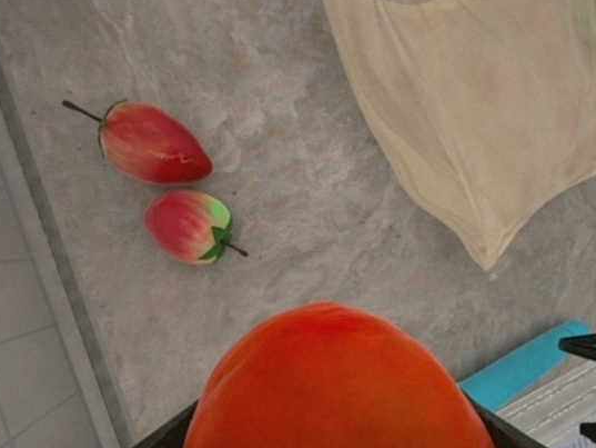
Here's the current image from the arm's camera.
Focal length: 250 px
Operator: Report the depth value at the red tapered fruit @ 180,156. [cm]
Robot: approx. 21.8 cm
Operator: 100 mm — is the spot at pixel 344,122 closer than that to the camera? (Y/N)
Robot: N
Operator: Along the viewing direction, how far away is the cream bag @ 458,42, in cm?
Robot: approx. 20.6 cm
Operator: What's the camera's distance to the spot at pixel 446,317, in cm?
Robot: approx. 28.2 cm
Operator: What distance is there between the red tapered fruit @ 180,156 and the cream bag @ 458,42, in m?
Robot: approx. 0.242 m
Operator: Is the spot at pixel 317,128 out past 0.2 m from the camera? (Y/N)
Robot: Y
